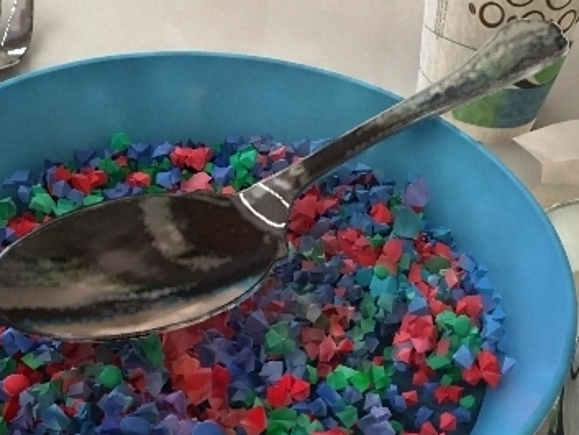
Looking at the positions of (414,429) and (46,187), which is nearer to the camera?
(414,429)

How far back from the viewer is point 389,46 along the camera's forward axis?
43.5cm

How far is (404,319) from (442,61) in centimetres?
17.3

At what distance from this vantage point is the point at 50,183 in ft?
0.80

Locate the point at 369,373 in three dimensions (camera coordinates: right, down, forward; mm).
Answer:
(20, 39, 200)

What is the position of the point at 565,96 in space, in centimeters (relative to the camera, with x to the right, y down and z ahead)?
(14.3, -6.3, 41.5)

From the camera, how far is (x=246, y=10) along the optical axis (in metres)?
0.45

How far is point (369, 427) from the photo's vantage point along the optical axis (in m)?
0.18

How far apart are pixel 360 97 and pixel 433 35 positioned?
0.11m

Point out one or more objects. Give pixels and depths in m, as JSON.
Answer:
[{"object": "metal spoon", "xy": [53, 286], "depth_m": 0.189}]

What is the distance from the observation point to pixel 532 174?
1.162ft

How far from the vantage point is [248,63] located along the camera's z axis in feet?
0.88

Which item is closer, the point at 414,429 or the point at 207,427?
the point at 207,427

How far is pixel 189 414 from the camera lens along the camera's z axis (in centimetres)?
19.4

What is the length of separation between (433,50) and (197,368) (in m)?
0.22

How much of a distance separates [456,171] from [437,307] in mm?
50

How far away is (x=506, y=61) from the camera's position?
0.901ft
